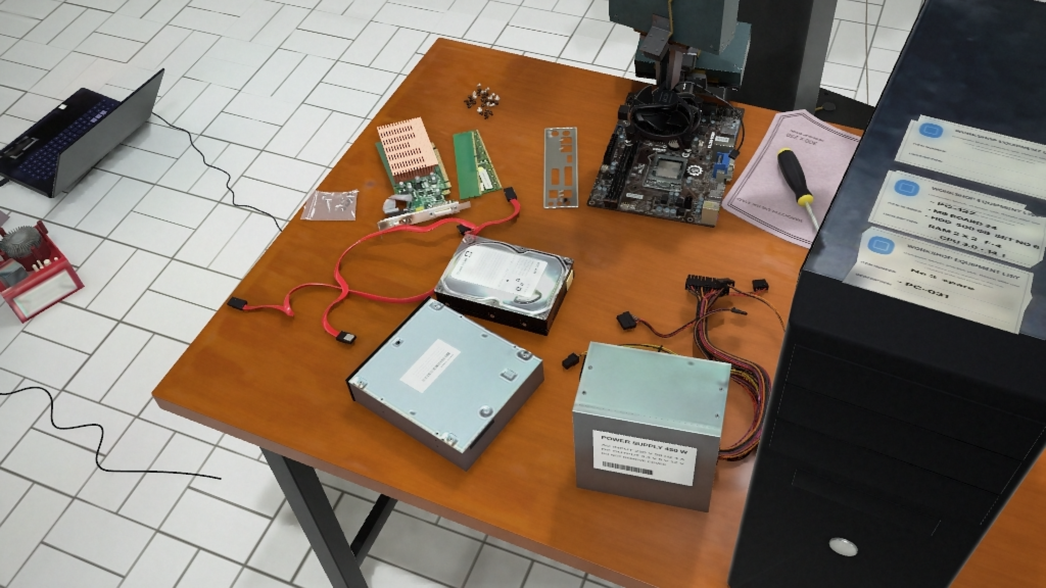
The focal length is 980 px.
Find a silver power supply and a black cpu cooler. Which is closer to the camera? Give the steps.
Silver power supply: pixel (637, 431), depth: about 92.9 cm
Black cpu cooler: pixel (656, 116), depth: about 123.7 cm
Compare the depths: 92.9 < 123.7
Closer to the camera: silver power supply
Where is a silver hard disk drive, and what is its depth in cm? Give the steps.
Pixel: (475, 275)
Edge pixels: (446, 267), (563, 298)
Apparent size = sqrt((563 - 446)^2 + (298 - 267)^2) = 121 px
True size: about 15.0 cm
Depth = focal length * true size / apparent size = 980 * 15.0 / 121 = 121.5 cm
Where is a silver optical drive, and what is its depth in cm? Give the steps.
Pixel: (463, 378)
Edge pixels: (385, 340), (510, 419)
Apparent size = sqrt((510 - 385)^2 + (419 - 340)^2) = 148 px
True size: about 17.5 cm
Depth = focal length * true size / apparent size = 980 * 17.5 / 148 = 115.9 cm
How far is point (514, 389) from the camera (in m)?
1.082
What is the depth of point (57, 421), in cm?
206.7
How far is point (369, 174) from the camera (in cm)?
138.4
